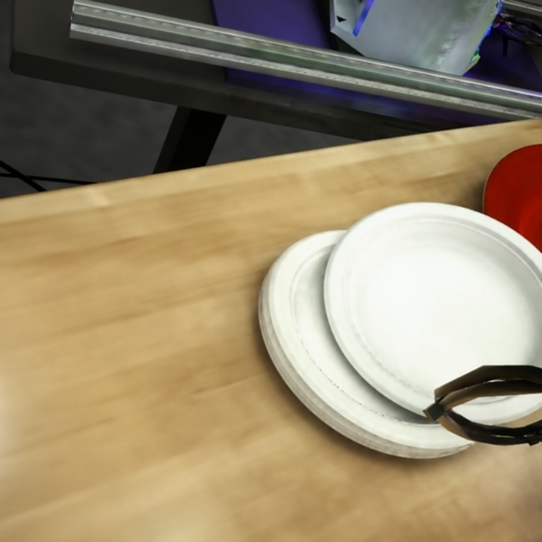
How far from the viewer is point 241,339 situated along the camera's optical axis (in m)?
0.497

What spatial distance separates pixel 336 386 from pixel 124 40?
1.553 ft

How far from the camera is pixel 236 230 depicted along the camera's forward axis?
55.0 cm

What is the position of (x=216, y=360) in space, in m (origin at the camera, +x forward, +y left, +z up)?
(0.481, 0.030, -0.049)

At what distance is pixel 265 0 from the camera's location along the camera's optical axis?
3.242 ft

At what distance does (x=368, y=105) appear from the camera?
3.073 feet

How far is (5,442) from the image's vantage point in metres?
0.408

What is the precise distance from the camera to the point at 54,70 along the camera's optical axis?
82.3 centimetres

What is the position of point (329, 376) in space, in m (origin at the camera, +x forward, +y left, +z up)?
(0.488, -0.032, -0.058)

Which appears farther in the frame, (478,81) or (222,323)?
(478,81)

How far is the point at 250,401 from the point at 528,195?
0.307 metres

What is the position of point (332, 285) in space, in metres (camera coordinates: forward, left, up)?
(0.516, -0.036, -0.008)

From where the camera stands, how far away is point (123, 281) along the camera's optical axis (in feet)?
1.615

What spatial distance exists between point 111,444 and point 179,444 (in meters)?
0.035

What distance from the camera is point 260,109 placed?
0.895m

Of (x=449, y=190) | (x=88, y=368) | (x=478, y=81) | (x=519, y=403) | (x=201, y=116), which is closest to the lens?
(x=88, y=368)

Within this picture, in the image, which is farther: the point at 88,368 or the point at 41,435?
the point at 88,368

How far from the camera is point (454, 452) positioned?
485mm

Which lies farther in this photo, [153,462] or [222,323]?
[222,323]

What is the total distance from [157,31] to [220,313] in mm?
401

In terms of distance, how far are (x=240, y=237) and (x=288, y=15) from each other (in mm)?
513

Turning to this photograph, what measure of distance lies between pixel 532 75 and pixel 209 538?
33.71 inches

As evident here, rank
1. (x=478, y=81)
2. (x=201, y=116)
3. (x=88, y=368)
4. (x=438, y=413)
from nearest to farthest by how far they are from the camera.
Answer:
(x=438, y=413), (x=88, y=368), (x=478, y=81), (x=201, y=116)
